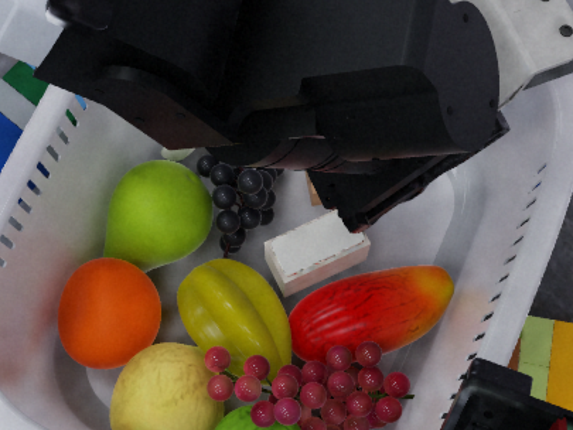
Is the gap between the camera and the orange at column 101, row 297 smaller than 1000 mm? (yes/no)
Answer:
Yes
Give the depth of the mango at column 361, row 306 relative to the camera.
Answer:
The distance between the lens and the mango at column 361, row 306 is 586 mm.
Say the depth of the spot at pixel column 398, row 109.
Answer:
In this image, the depth of the spot at pixel column 398, row 109 is roughly 344 mm.
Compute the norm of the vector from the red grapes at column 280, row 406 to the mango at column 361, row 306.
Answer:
The mango at column 361, row 306 lies at a distance from the red grapes at column 280, row 406 of about 88 mm.
